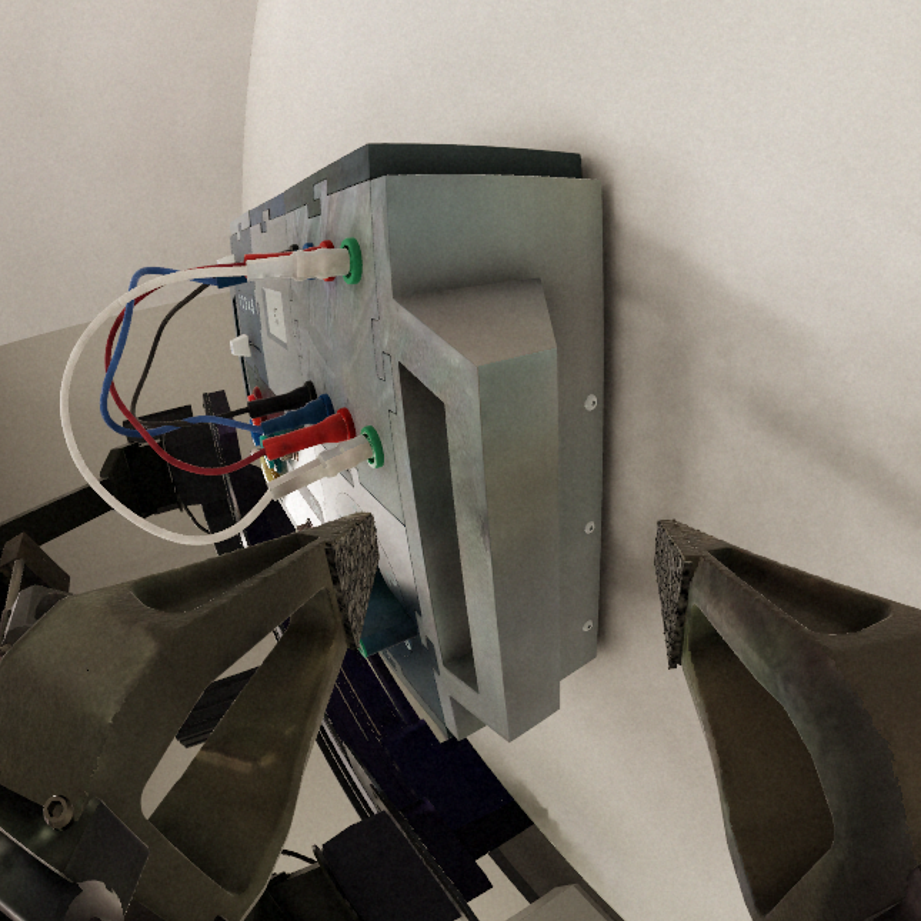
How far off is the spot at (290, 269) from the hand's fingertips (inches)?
3.7 in away.
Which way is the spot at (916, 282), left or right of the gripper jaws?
Looks like right.
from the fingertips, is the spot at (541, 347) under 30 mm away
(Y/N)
N.
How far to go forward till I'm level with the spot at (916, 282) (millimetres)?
Around 18 mm to go.
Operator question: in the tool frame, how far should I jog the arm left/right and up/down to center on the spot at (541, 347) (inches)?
Go 0.2 in right and 1.5 in up.
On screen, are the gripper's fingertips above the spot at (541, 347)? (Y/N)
N.
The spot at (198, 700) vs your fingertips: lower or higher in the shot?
The spot at (198, 700) is lower in the shot.
